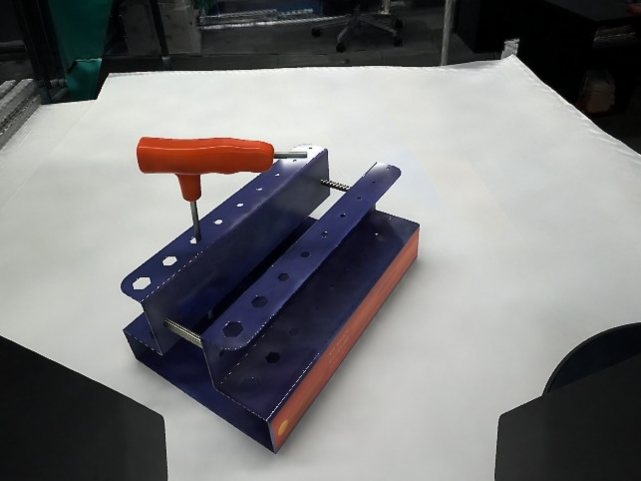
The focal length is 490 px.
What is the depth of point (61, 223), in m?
0.47
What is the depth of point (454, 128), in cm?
57.4
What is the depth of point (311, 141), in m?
0.57
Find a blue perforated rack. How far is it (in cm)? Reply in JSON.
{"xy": [300, 325], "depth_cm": 30.8}
